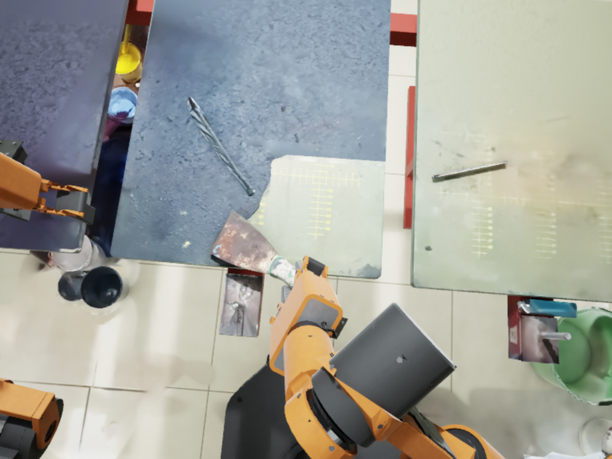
the metal plate located at (240, 291) depth from viewpoint:
65.3 centimeters.
distance from camera to the thin metal strip located at (498, 164):
67.4 centimeters.
distance the metal plate located at (240, 291) to the teal block located at (528, 305):
42.8 centimeters.
the rusty scraper located at (240, 252) camera range:
62.9 centimeters.
